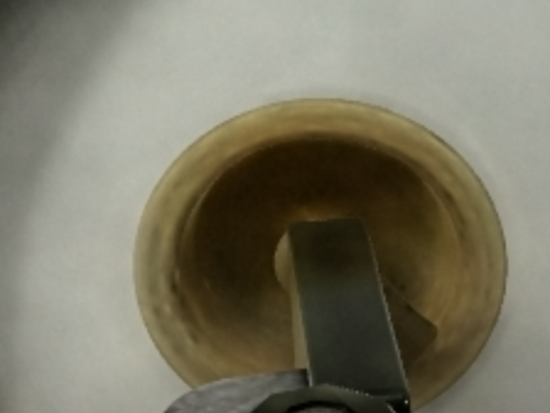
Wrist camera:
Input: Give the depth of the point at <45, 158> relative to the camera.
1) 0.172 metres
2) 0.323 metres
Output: 1)
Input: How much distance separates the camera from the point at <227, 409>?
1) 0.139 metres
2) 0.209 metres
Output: 1)
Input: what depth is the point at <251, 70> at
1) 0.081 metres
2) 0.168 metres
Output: 2)
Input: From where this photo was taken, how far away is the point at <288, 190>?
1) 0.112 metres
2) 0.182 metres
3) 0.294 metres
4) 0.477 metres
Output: 2)
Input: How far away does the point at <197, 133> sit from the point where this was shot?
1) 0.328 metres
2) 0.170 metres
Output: 2)
